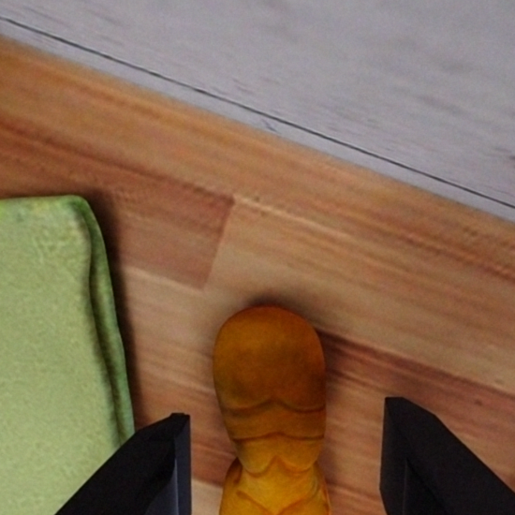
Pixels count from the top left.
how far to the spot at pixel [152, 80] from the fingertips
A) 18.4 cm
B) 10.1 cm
B) 10.1 cm
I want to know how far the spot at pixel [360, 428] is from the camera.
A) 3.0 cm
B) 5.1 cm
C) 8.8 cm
C) 8.8 cm
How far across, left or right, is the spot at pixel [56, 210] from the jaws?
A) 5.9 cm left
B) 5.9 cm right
A) 5.9 cm left
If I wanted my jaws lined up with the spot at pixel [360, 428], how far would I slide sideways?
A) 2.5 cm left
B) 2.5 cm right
B) 2.5 cm right
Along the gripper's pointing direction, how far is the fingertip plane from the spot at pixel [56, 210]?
0.9 cm
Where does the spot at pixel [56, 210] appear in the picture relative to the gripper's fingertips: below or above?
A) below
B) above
B) above
